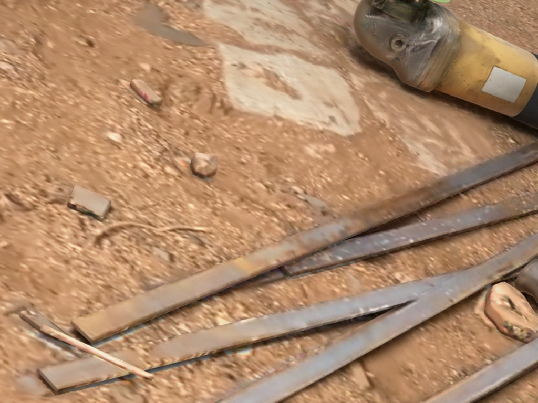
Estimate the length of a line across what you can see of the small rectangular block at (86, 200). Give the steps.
Real span ≈ 2.7 cm
Opposite edges: (70, 194), (107, 210)
Span in pixels = √((107 − 70)² + (210 − 194)²) = 40 px
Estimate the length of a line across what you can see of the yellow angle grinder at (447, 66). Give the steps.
Real span ≈ 6.9 cm
Opposite edges: (438, 90), (466, 22)
Span in pixels = √((466 − 438)² + (90 − 22)²) = 74 px
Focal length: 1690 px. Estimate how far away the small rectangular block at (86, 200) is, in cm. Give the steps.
Depth = focal length × real span ÷ span in pixels = 1690 × 2.7 ÷ 40 = 114.1 cm
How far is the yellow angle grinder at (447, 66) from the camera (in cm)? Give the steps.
Depth = focal length × real span ÷ span in pixels = 1690 × 6.9 ÷ 74 = 157.6 cm
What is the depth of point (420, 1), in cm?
156.1
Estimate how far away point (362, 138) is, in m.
1.406
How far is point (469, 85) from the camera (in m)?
1.547
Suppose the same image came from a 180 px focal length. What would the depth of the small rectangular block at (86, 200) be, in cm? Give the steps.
Depth = focal length × real span ÷ span in pixels = 180 × 2.7 ÷ 40 = 12.2 cm
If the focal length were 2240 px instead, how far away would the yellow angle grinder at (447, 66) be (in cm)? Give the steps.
Depth = focal length × real span ÷ span in pixels = 2240 × 6.9 ÷ 74 = 208.9 cm
